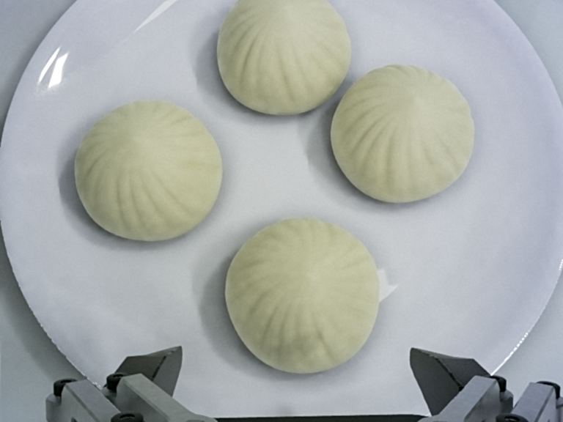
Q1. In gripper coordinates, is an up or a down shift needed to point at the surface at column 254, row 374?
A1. For pointing at the surface at column 254, row 374, the required vertical shift in the gripper's frame is down.

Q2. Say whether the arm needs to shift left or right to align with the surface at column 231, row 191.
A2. It's left for the surface at column 231, row 191.

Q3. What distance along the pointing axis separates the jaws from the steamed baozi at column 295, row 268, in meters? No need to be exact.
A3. 0.03 m along the approach axis.

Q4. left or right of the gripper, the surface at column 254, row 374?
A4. The surface at column 254, row 374? left.

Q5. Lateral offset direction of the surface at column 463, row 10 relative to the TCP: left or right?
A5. Right!

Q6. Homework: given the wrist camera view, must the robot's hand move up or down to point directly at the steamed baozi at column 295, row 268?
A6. Head up to aim at the steamed baozi at column 295, row 268.

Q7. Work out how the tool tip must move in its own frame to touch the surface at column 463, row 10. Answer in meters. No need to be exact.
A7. Measured from the fingertips in the tool frame, the surface at column 463, row 10 lies 0.11 m right, 0.17 m up and 0.13 m forward.

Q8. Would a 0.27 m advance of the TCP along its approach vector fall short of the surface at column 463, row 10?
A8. no

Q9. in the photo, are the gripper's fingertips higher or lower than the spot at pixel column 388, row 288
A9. In the photo, the gripper's fingertips appear lower than the spot at pixel column 388, row 288.

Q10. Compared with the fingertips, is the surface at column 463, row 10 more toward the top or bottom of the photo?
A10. The surface at column 463, row 10 is nearer the top of the photo than the fingertips.

